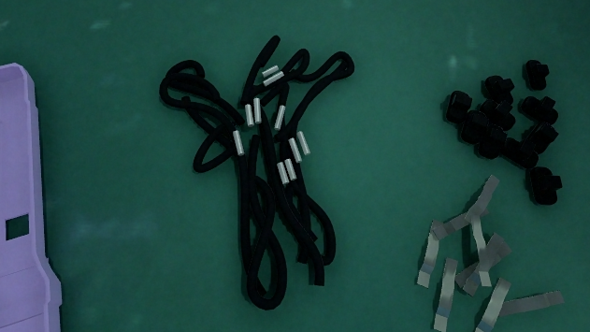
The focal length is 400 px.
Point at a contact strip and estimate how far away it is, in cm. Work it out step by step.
Location: (445, 306)
Edge pixels: (439, 330), (453, 259)
Size in the image = sqrt((453 - 439)**2 + (330 - 259)**2) = 72 px
Actual size ~ 2.0 cm
Distance = focal length * actual size / size in the image = 400 * 2.0 / 72 = 11.1 cm
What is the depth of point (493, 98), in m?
0.143
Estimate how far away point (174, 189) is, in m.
0.125
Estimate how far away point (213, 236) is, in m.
0.120
